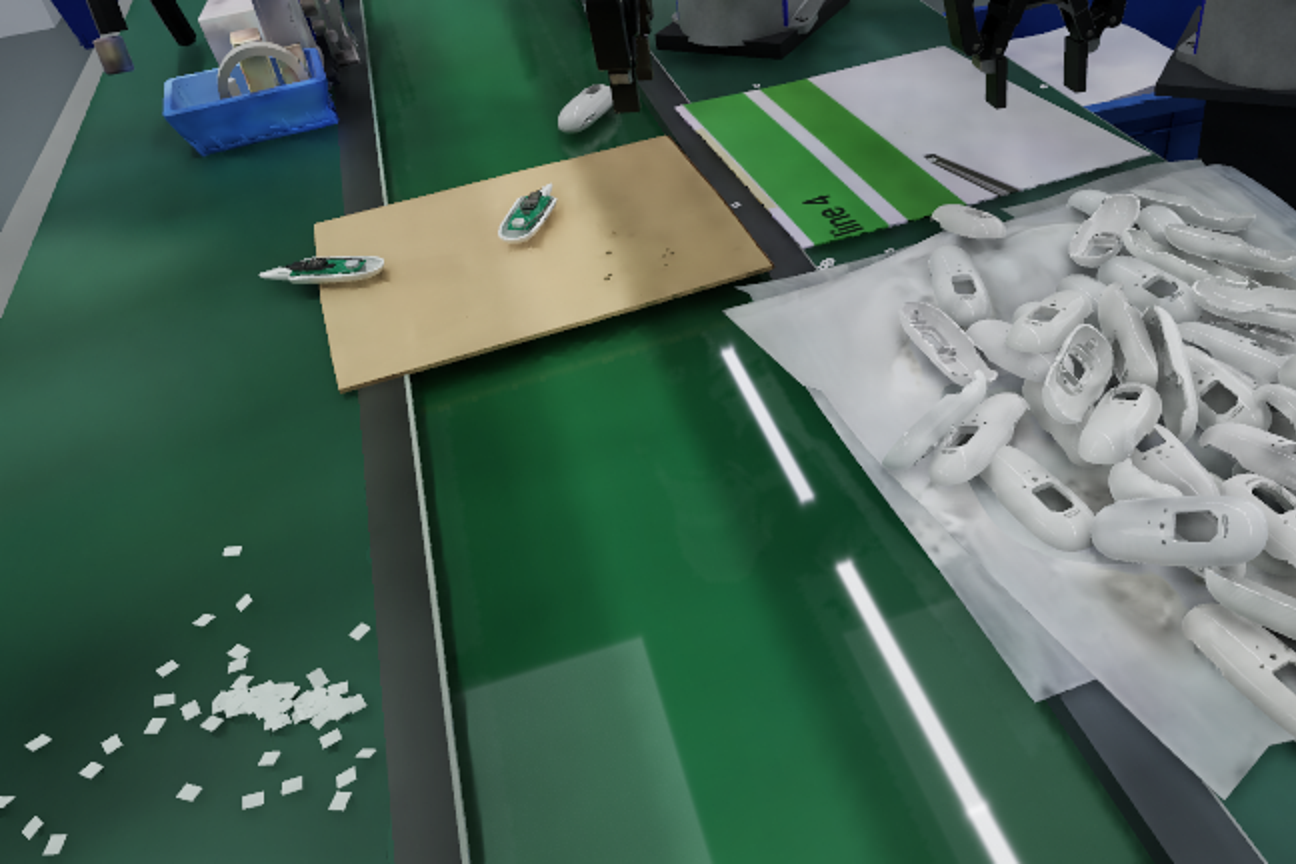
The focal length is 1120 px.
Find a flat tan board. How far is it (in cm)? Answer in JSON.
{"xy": [427, 309], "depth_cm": 92.0}
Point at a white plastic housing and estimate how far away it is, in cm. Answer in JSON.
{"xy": [983, 223], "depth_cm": 87.7}
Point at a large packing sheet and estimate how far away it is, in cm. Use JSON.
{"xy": [1027, 661], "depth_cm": 57.6}
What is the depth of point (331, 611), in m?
0.665
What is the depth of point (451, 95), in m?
1.362
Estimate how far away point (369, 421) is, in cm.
80.9
